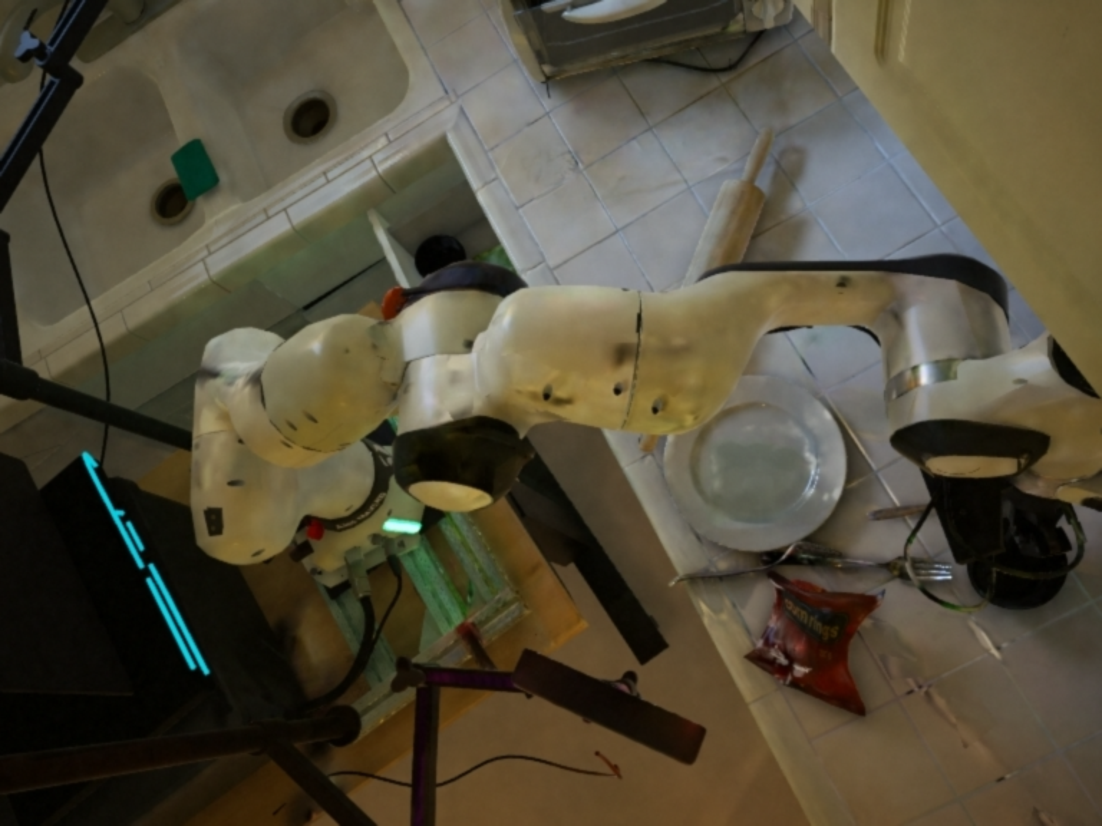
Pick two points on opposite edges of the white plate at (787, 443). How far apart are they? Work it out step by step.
Physical size ≈ 20.9 cm
Edge pixels: (691, 524), (829, 411)
Size in pixels = √((829 - 691)² + (524 - 411)²) = 178 px
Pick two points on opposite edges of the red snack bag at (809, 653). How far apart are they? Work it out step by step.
Physical size ≈ 11.5 cm
Edge pixels: (803, 692), (820, 588)
Size in pixels = √((820 - 803)² + (692 - 588)²) = 105 px
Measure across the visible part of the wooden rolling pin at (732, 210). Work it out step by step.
Physical size ≈ 5.8 cm
Edge pixels: (714, 203), (757, 220)
Size in pixels = √((757 - 714)² + (220 - 203)²) = 46 px
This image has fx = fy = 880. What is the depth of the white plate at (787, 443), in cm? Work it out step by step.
Depth = focal length · physical size / size in pixels = 880 · 20.9 / 178 = 103.3 cm
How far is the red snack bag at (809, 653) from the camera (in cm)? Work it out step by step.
Depth = focal length · physical size / size in pixels = 880 · 11.5 / 105 = 96.4 cm
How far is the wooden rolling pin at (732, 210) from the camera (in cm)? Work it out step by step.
Depth = focal length · physical size / size in pixels = 880 · 5.8 / 46 = 111.0 cm
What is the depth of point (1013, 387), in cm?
63.1
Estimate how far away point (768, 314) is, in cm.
68.5
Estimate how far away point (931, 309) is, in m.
0.690
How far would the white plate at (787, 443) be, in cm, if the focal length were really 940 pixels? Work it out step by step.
Depth = focal length · physical size / size in pixels = 940 · 20.9 / 178 = 110.4 cm
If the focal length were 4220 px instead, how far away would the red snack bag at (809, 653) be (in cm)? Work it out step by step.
Depth = focal length · physical size / size in pixels = 4220 · 11.5 / 105 = 462.2 cm
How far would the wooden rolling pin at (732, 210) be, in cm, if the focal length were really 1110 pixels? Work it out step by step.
Depth = focal length · physical size / size in pixels = 1110 · 5.8 / 46 = 140.0 cm
